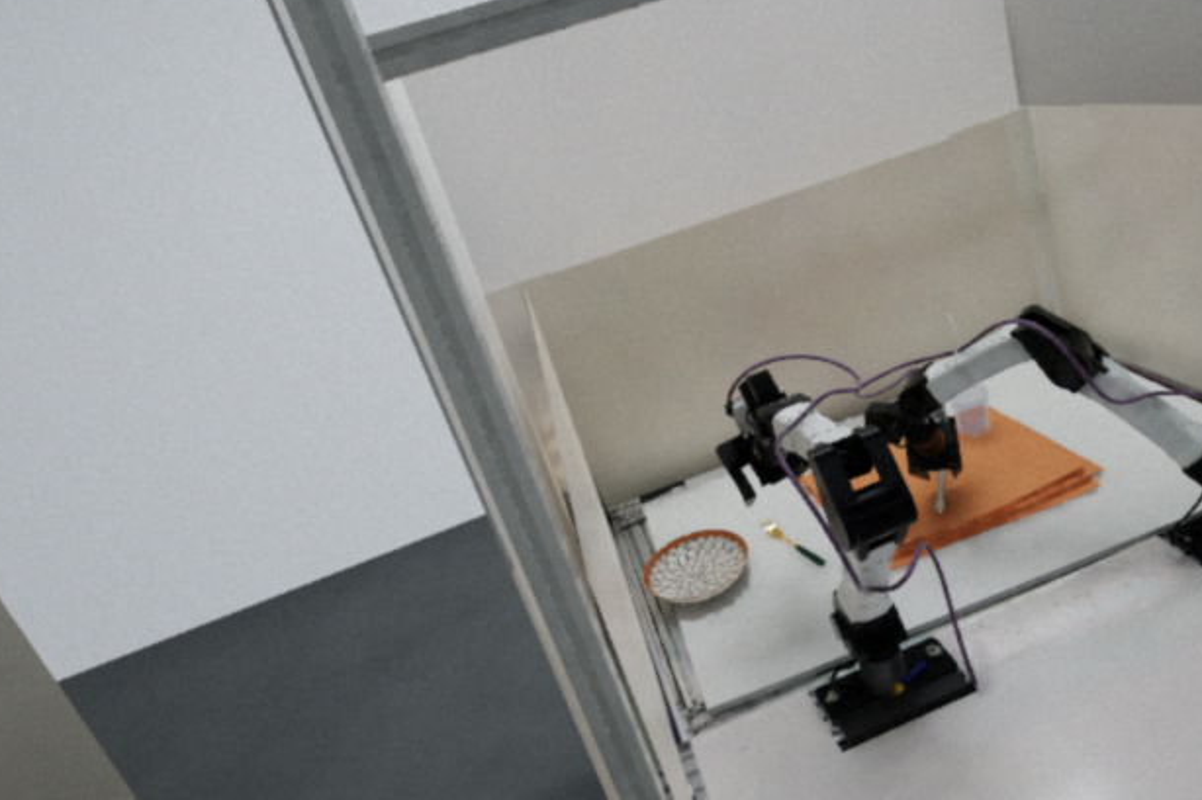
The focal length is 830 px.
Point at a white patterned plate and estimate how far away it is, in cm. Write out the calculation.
Location: (668, 570)
Opposite edges: (644, 583), (747, 549)
Apparent span = √((747 − 644)² + (583 − 549)²) = 108 px
Actual span ≈ 20.3 cm
Depth = focal length × actual span ÷ apparent span = 830 × 20.3 ÷ 108 = 156.0 cm
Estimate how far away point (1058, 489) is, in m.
1.486
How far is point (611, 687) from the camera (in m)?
0.622
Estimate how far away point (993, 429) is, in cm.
174.1
